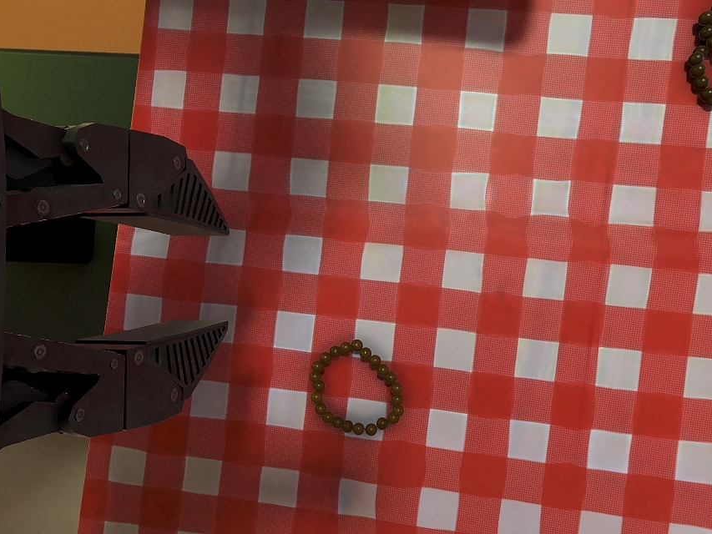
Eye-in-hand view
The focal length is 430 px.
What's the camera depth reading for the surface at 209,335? 18.4 centimetres, roughly.
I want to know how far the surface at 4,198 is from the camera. Close to 7.2 centimetres.
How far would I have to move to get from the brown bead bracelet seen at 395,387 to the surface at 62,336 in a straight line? ~69.6 centimetres
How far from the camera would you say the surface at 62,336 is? About 73.1 centimetres from the camera.
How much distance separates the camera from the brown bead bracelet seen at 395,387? Roughly 27.2 centimetres from the viewpoint.
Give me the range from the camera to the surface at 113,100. Estimated at 72.7 centimetres.
